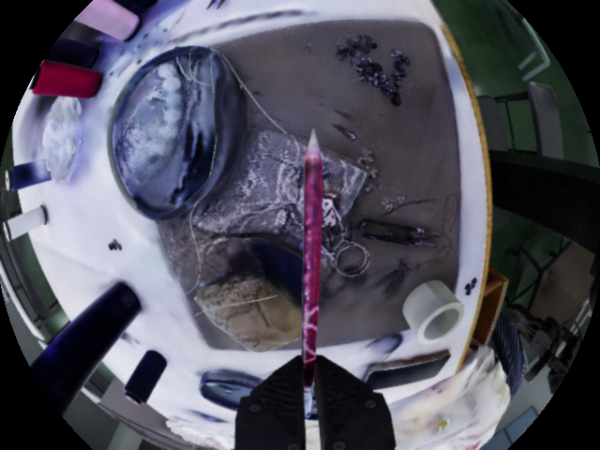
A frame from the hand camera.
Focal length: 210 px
Question: Say whether the crumpled whitish plastic bag at (71, 156) sits closer to the lens than the pen at (311, 250) does.
Answer: nope

Question: Say whether the point at (367, 300) sits closer to the lens than the grey brown work mat at (289, 63) does.
Answer: nope

Question: Say whether the point at (212, 176) sits closer to the lens than the dark snips at (399, 240) does.
Answer: yep

